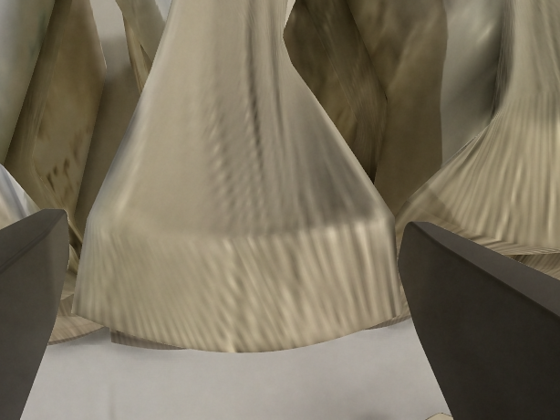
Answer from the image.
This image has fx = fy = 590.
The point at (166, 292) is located 4.1 cm from the end effector's fingertips.
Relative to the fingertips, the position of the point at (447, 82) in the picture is higher.
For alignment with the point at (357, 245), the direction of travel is right.
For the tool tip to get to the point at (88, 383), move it 7.2 cm left, 18.0 cm down and 16.0 cm forward.
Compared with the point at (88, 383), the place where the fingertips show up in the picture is higher.
